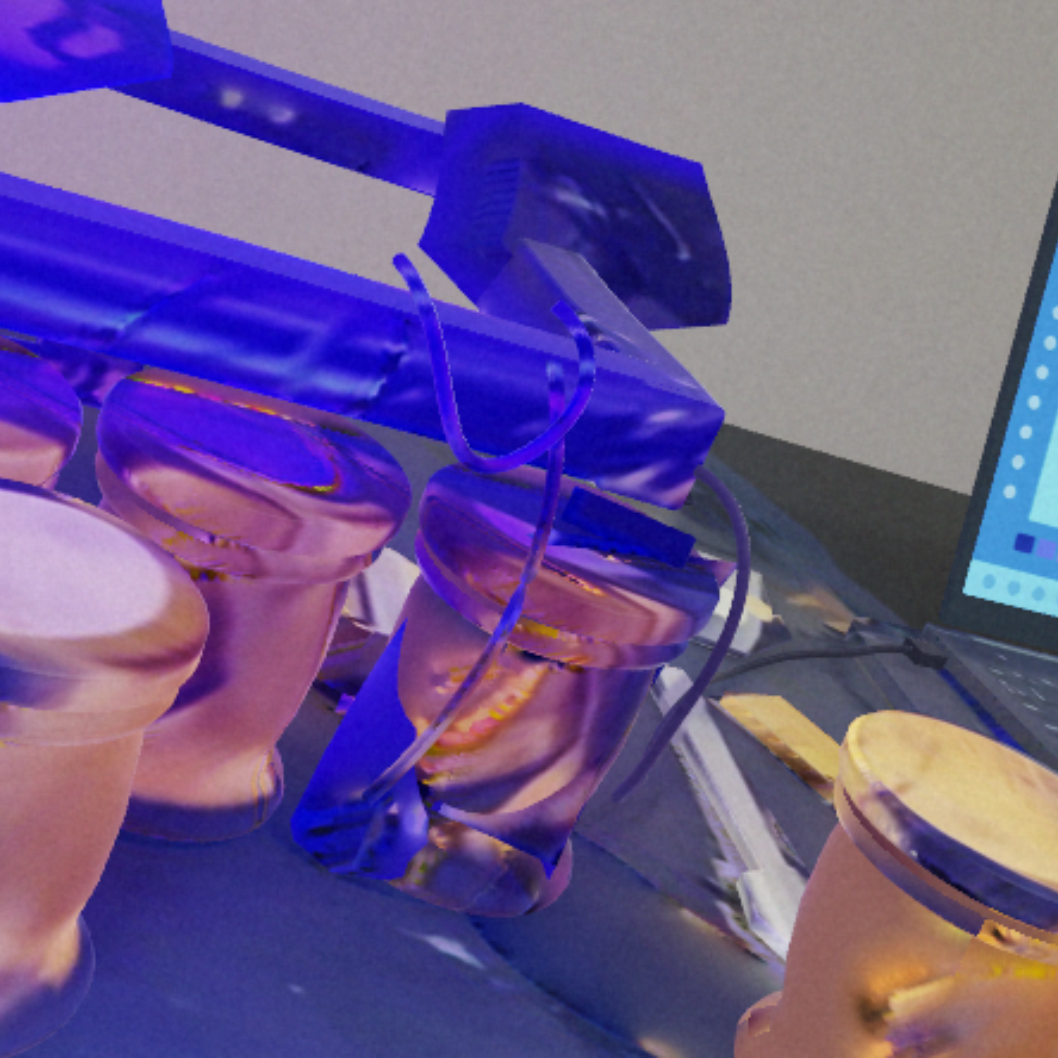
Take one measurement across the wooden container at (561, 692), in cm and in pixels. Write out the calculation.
Actual size ≈ 11.8 cm
Opposite edges: (446, 907), (635, 555)
Size in pixels = √((635 − 446)² + (907 − 555)²) = 400 px
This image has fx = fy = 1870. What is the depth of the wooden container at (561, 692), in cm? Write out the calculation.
Depth = focal length × actual size / size in pixels = 1870 × 11.8 / 400 = 55.2 cm
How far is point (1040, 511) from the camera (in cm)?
88.4
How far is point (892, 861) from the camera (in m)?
0.486
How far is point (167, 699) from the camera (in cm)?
42.3
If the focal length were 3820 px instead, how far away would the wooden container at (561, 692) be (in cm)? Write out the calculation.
Depth = focal length × actual size / size in pixels = 3820 × 11.8 / 400 = 112.7 cm
